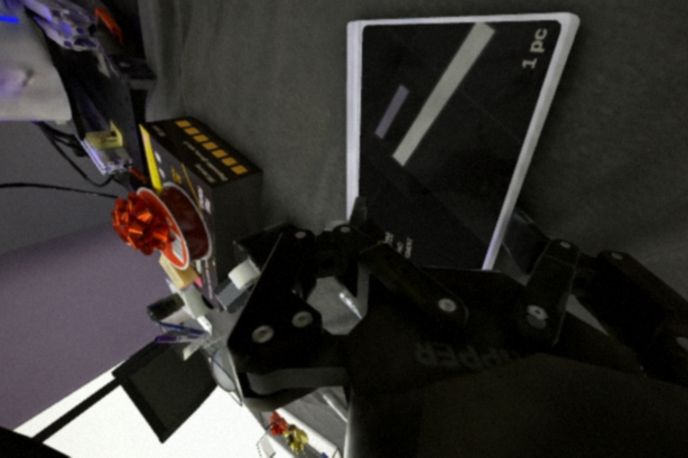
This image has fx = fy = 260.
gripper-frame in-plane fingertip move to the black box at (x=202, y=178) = Left by 0.21 m, down by 0.01 m.
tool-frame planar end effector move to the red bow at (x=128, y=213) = Left by 0.29 m, down by 0.04 m.
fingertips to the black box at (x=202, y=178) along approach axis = 0.08 m.
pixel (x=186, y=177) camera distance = 0.26 m.
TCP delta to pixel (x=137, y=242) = Left by 0.28 m, down by 0.07 m, forward by 0.05 m.
